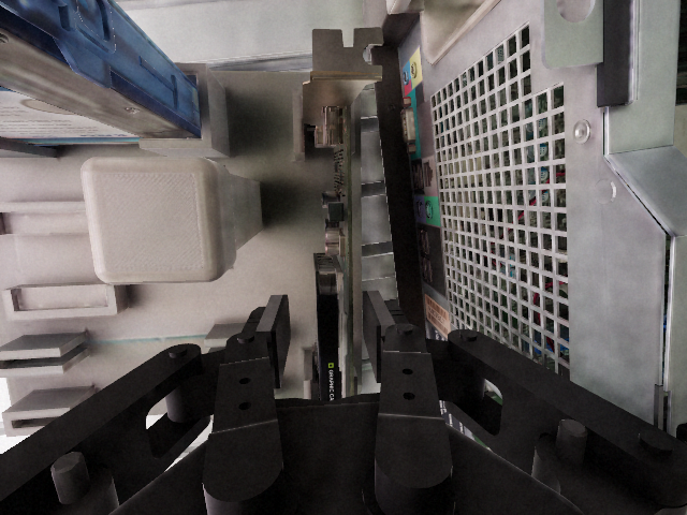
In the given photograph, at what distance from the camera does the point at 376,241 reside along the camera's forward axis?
237 mm

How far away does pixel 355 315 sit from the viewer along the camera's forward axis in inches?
9.31

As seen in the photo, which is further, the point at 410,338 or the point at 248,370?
the point at 410,338

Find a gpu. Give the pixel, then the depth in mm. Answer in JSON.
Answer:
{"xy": [332, 295], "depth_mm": 152}

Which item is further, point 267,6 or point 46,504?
point 267,6

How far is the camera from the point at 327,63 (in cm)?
9.5

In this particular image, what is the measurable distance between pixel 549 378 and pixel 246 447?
7.2 centimetres

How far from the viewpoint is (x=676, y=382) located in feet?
0.23

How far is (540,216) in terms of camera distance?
102 millimetres

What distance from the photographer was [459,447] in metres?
0.07

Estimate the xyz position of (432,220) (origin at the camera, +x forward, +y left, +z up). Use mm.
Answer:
(190, -47, 20)

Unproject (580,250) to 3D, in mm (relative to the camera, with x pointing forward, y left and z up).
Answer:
(88, -58, 2)

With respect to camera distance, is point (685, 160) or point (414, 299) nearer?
point (685, 160)

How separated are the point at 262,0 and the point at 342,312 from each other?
0.18 metres

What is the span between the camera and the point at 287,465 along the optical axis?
6.6cm

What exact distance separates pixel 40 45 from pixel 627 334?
142 mm

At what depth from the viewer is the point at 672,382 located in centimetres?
7.1
